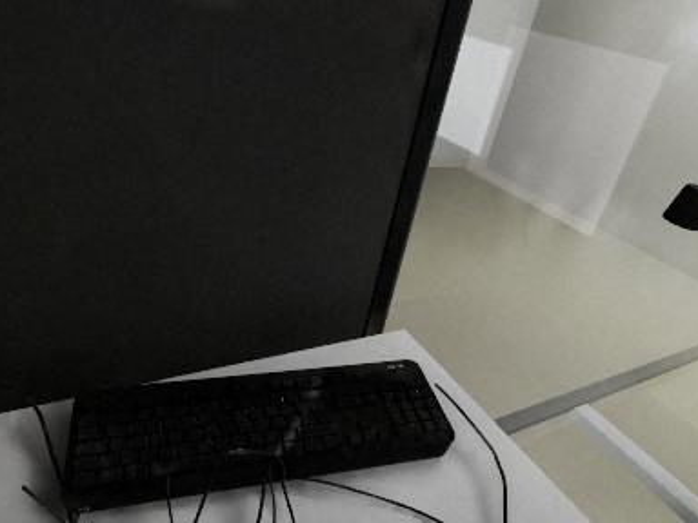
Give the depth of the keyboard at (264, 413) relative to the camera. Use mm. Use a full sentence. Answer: The camera sees the keyboard at (264, 413) at a depth of 640 mm.
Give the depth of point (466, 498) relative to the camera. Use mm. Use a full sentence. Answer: The camera sees point (466, 498) at a depth of 619 mm.
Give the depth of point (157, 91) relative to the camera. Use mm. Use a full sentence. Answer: The camera sees point (157, 91) at a depth of 578 mm.
